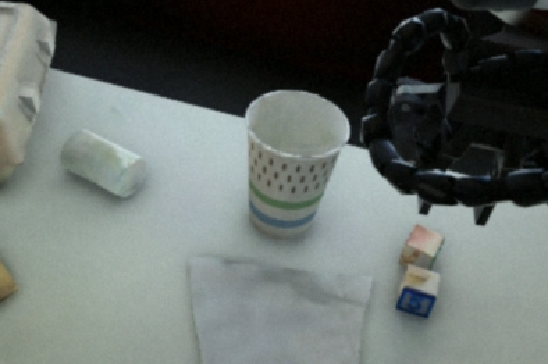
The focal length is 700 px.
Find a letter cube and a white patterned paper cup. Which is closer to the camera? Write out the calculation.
Letter cube: pixel (415, 296), depth ≈ 57.6 cm
White patterned paper cup: pixel (299, 152), depth ≈ 64.7 cm
Compare the depths: 57.6 < 64.7
Answer: letter cube
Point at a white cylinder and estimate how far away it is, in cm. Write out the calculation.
Location: (93, 156)
Opposite edges: (64, 143), (140, 181)
Apparent size = √((140 - 64)² + (181 - 143)²) = 85 px
True size ≈ 7.5 cm
Distance = focal length · true size / apparent size = 700 · 7.5 / 85 = 61.8 cm
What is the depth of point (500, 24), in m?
0.393
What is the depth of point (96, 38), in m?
1.260
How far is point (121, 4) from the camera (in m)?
1.308
